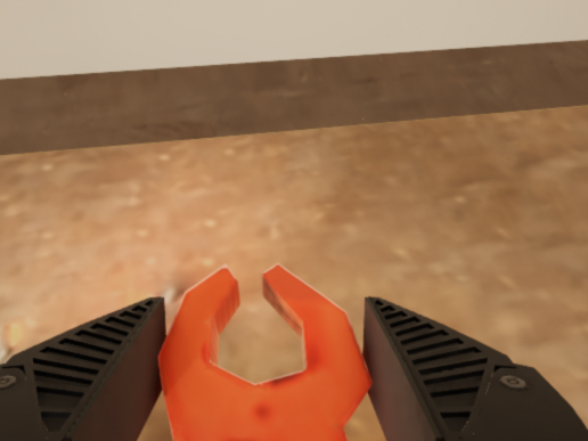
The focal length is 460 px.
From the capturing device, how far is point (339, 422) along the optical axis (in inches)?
4.94

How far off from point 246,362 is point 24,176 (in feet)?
0.577

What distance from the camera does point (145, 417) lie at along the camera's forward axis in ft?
0.397

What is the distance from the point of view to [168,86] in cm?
134.6

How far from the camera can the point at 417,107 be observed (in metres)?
1.336

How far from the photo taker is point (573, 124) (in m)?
0.305

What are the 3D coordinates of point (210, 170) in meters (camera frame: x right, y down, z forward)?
(-0.051, -0.030, 0.277)

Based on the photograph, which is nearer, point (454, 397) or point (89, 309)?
point (454, 397)

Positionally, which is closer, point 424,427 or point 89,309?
point 424,427

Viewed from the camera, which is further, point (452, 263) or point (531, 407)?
point (452, 263)

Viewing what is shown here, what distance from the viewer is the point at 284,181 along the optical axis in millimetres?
274

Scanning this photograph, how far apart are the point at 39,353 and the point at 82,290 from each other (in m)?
0.139

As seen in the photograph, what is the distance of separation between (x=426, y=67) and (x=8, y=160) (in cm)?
136.3

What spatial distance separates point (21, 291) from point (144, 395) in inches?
5.99

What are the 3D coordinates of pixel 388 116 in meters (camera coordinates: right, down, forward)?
(0.266, -0.294, 1.312)

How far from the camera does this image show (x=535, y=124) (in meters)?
0.304

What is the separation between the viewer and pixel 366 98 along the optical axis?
1348 mm
